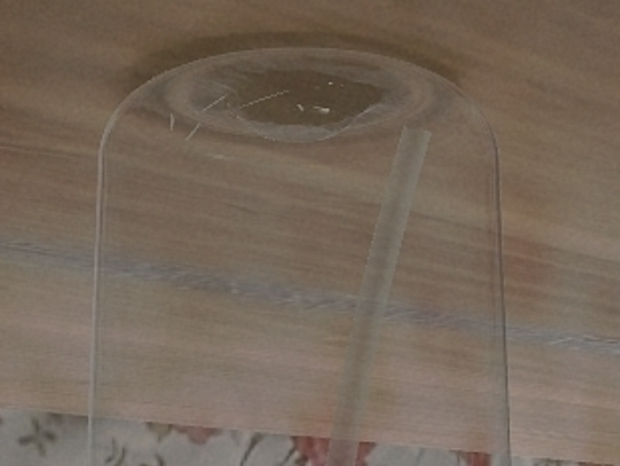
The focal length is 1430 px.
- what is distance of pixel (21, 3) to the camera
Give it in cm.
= 18.3
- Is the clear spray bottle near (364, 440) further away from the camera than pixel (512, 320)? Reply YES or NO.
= NO.
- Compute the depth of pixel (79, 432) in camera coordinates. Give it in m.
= 0.626
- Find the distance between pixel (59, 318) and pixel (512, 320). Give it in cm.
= 12.7
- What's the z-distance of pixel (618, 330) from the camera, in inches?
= 16.5
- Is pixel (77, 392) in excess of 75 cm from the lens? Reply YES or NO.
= NO.
